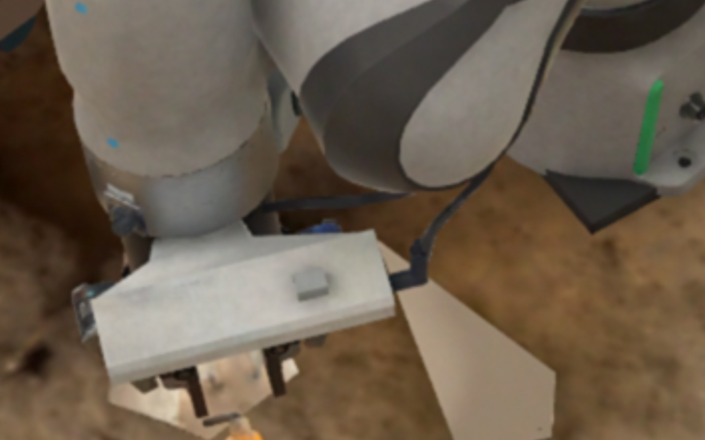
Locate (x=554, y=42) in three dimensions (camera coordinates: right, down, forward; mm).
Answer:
(85, -74, 1208)

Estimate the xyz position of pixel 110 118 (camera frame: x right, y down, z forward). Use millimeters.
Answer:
(-105, -44, 1260)

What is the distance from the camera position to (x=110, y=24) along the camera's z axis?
47.43 inches

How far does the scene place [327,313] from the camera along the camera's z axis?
4.220ft

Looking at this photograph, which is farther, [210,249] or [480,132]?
[210,249]

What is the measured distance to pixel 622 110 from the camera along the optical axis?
166.2cm

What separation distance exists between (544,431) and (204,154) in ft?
1.20

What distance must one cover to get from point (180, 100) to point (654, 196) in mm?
528

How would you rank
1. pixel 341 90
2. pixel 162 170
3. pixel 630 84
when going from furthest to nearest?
pixel 630 84
pixel 162 170
pixel 341 90

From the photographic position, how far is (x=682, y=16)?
163.5cm

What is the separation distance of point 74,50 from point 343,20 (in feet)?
0.39

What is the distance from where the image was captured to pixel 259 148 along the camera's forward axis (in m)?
1.30

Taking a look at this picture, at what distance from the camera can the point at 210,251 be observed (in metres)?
1.30

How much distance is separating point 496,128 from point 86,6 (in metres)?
0.18

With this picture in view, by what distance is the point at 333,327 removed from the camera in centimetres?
129.8

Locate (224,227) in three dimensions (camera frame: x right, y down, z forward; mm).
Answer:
(-58, 4, 1314)

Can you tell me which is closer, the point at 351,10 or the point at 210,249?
the point at 351,10

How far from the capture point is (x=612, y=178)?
67.07 inches

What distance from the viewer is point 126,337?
50.55 inches

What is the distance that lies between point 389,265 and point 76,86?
17.92 inches

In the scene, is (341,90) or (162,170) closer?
(341,90)

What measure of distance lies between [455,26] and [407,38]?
0.02 metres

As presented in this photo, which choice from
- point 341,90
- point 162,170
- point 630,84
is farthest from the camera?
point 630,84
